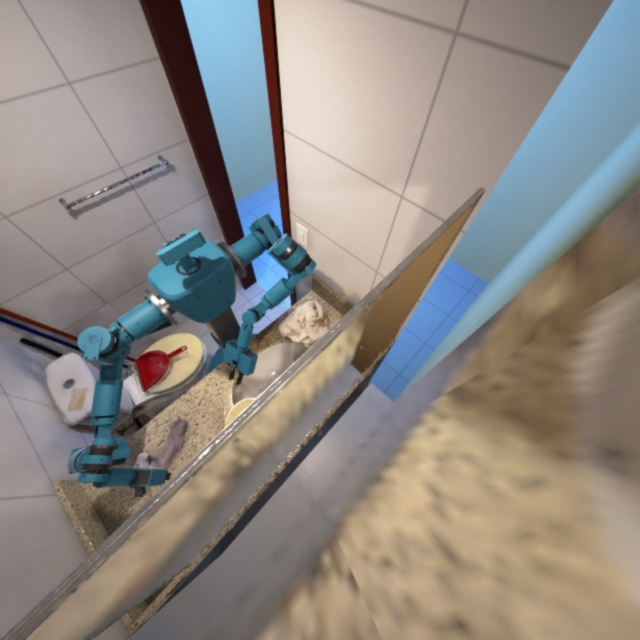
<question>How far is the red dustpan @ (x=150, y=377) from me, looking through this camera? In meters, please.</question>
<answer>1.788 metres.</answer>
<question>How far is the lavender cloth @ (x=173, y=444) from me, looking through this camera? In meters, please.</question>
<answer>1.157 metres.</answer>
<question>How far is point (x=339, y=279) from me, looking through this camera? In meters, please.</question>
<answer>1.365 metres.</answer>
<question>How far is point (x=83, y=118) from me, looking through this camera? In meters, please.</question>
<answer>1.197 metres.</answer>
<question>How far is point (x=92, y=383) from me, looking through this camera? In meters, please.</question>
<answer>1.435 metres.</answer>
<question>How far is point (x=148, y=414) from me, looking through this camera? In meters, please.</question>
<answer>2.007 metres.</answer>
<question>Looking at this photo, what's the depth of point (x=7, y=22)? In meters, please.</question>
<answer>0.922 metres.</answer>
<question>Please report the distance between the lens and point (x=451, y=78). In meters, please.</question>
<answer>0.565 metres.</answer>
